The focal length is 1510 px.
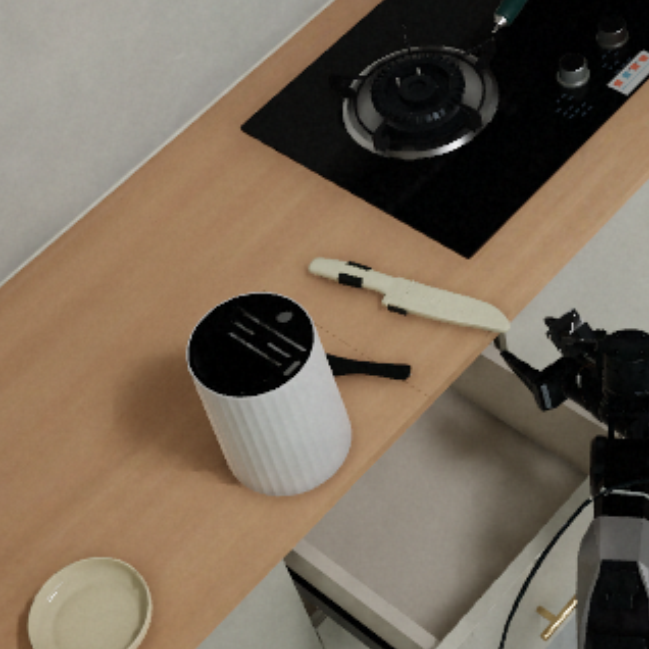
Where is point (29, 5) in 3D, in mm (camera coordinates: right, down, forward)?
(-359, -389, 1858)

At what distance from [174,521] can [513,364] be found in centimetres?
43.4

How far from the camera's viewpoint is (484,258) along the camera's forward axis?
1908mm

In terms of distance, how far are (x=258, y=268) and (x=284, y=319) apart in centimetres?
26.1

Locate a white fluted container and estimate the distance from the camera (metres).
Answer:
[280, 425], 1.645 metres

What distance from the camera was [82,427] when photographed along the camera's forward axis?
186.8cm

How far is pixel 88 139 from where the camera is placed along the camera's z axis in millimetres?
2036

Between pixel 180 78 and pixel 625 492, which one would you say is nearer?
pixel 625 492

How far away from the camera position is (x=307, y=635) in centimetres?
189.9

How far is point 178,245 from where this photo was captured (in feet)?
6.635

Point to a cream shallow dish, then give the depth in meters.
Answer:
[96,617], 1.693 meters

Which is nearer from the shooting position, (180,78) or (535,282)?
(535,282)

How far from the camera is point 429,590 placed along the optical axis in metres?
1.864

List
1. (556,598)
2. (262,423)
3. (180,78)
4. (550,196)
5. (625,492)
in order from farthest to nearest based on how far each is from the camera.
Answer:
(180,78)
(550,196)
(556,598)
(262,423)
(625,492)

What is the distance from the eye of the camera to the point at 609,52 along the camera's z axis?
208.0 centimetres

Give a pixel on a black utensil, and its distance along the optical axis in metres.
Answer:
(345,368), 1.820 metres

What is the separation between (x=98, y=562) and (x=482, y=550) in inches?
19.08

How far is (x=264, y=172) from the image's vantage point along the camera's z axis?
207.5 centimetres

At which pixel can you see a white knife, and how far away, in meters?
(352, 278), 1.908 meters

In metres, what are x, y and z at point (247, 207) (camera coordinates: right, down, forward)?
(-0.103, -0.158, 2.041)

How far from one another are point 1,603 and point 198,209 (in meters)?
0.607
